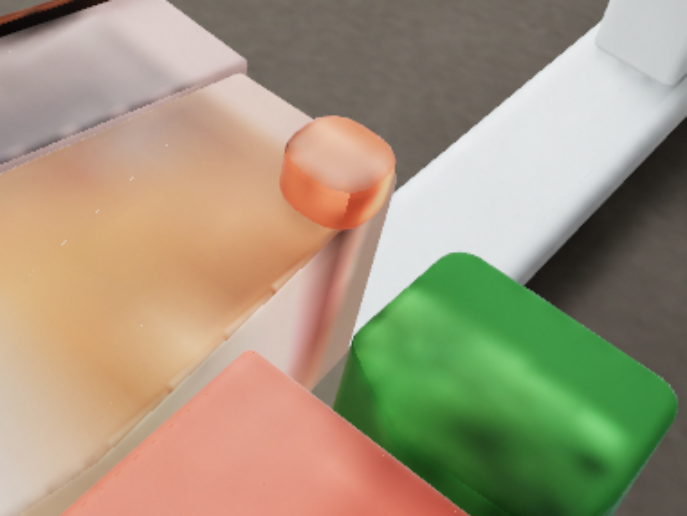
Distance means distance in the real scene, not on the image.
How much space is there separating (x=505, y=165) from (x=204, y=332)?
0.347 meters

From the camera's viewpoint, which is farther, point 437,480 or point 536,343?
point 536,343

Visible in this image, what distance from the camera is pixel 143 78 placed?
11.17 inches

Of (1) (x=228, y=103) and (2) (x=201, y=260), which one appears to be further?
(1) (x=228, y=103)

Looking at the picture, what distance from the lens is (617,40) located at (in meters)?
0.625

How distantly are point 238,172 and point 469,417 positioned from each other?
0.075 meters

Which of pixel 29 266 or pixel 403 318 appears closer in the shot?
pixel 29 266

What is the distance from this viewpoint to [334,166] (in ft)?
0.832

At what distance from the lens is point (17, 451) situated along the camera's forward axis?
0.211 meters

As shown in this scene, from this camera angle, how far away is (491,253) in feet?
1.707

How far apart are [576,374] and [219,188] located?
90mm

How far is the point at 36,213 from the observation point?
9.81 inches

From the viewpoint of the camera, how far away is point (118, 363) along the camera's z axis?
0.747 feet

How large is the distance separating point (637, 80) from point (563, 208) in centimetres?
11.8

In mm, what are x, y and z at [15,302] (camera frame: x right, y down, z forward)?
(-64, 9, 233)

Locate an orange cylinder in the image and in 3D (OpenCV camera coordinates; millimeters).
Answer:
[329,179], at (-3, -17, 251)

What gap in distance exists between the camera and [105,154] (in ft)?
0.868

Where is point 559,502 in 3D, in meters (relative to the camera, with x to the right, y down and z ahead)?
(0.044, 0.049, 0.242)
